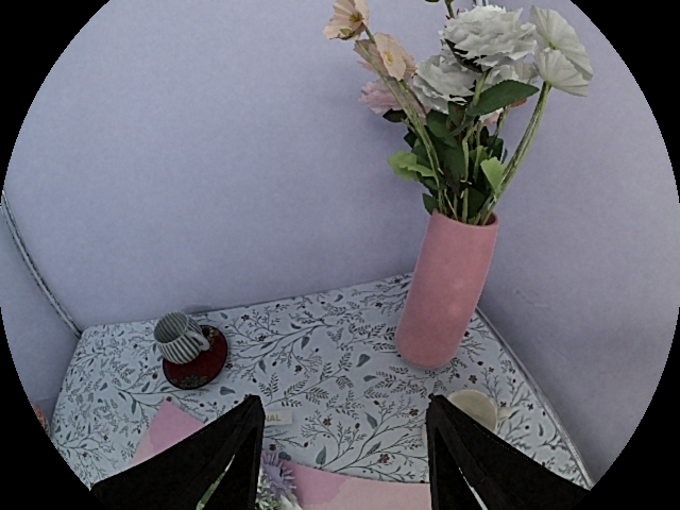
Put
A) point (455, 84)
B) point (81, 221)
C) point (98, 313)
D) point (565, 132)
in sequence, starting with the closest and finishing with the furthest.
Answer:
point (455, 84) < point (565, 132) < point (81, 221) < point (98, 313)

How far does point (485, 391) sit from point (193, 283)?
0.622 m

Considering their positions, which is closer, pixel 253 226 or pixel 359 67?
pixel 359 67

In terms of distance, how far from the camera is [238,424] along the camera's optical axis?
0.061 m

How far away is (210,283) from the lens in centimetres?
46.6

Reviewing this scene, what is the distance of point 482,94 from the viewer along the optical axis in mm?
129

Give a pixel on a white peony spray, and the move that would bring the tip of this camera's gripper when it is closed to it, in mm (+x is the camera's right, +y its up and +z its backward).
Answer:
(472, 54), offset (84, 197, -14)

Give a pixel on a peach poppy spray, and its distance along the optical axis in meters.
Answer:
[379, 49], 0.147 meters

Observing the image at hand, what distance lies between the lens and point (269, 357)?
0.408 metres

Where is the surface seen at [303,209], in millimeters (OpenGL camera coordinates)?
(-68, 84, -431)

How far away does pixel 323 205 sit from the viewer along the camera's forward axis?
0.436 m

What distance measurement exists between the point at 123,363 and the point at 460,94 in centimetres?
74.9

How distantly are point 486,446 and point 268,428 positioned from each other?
368 mm

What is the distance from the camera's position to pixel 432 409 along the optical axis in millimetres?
78

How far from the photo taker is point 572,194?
9.54 inches

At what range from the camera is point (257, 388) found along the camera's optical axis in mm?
354

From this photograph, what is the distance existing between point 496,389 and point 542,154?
42.4 cm

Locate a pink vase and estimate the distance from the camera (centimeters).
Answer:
(459, 288), 26.5 centimeters

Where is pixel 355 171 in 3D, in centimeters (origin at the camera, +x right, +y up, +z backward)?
(2.8, 15.2, -41.2)

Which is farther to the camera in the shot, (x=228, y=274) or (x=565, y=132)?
(x=228, y=274)

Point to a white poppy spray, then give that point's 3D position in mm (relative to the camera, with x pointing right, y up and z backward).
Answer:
(497, 170), at (152, 82, -184)
